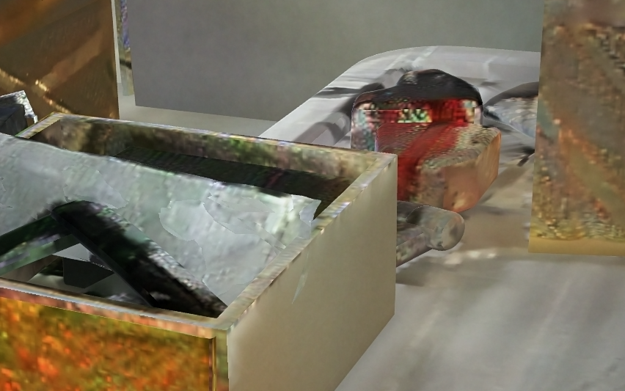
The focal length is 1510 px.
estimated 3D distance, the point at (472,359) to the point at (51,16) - 96.1 centimetres.
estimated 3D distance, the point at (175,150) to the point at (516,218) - 14.8 centimetres.
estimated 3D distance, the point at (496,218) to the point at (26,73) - 84.4 centimetres.
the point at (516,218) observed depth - 59.6 centimetres.
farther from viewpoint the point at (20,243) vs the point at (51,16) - The point at (51,16).
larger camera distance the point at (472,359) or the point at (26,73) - The point at (26,73).
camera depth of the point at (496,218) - 59.7 centimetres.
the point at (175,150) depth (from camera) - 52.7 centimetres.
